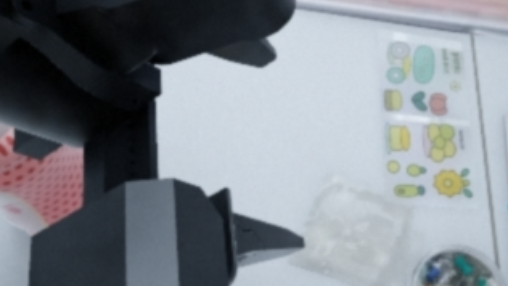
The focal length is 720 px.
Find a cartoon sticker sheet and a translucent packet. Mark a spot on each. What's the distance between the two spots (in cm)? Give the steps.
Cartoon sticker sheet: at (412, 100), depth ≈ 55.2 cm
Translucent packet: at (351, 243), depth ≈ 49.7 cm
Offset across the image ≈ 11.0 cm
Depth offset = 55.2 - 49.7 = 5.5 cm
Total distance = sqrt(offset across the image^2 + depth offset^2) = sqrt(11.0^2 + 5.5^2) = 12.3 cm
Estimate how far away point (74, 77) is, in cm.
19.6
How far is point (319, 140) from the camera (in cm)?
53.8
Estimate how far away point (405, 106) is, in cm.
54.9
